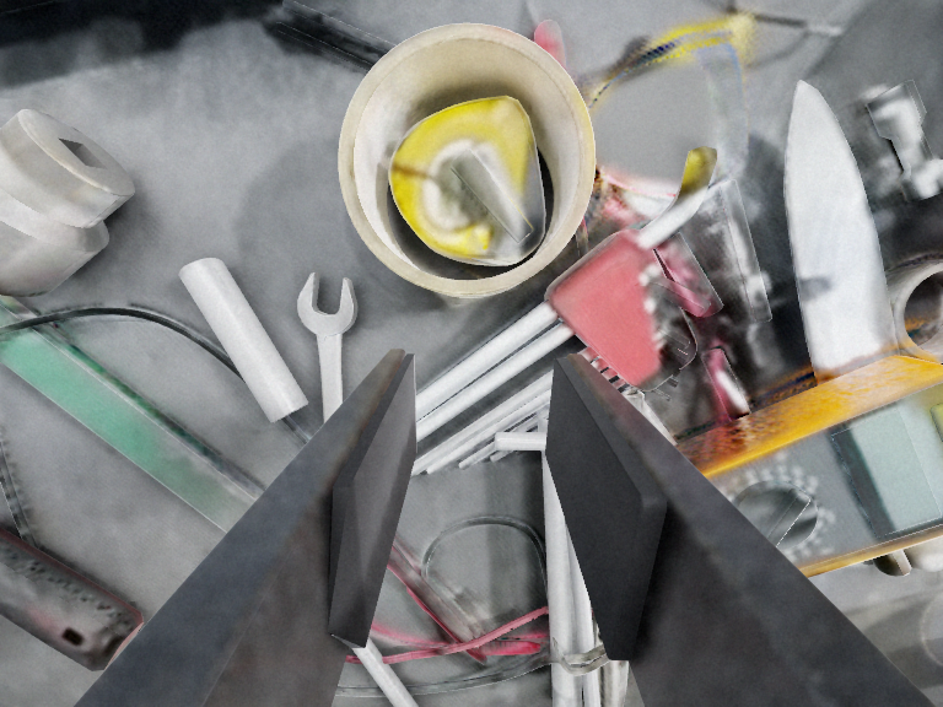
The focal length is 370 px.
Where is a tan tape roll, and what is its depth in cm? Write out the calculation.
Position in the image: (483, 65)
Edge pixels: (406, 279), (527, 38)
Apparent size = sqrt((527 - 406)^2 + (279 - 38)^2) = 270 px
True size ≈ 9.0 cm
Distance = focal length * true size / apparent size = 370 * 9.0 / 270 = 12.3 cm
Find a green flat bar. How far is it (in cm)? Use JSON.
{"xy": [93, 397], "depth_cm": 18.5}
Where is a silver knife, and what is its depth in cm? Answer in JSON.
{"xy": [828, 298], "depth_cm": 16.4}
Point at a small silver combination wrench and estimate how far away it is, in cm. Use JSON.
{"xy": [329, 361], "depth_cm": 18.2}
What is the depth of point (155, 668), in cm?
2.5
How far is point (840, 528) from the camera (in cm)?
15.7
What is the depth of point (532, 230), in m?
0.147
